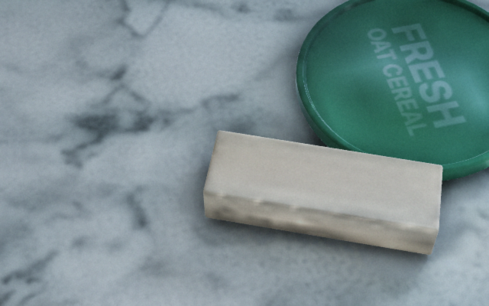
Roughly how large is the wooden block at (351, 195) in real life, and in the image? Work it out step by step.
Real size ≈ 7.3 cm
Opposite edges: (207, 172), (439, 210)
Size in the image = √((439 − 207)² + (210 − 172)²) = 235 px
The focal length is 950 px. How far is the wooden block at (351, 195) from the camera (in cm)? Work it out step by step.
Depth = focal length × real size / size in the image = 950 × 7.3 / 235 = 29.5 cm
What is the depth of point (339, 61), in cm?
34.2
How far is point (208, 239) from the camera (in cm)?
30.6
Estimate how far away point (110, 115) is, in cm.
33.6
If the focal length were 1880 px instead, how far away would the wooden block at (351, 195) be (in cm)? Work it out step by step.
Depth = focal length × real size / size in the image = 1880 × 7.3 / 235 = 58.4 cm
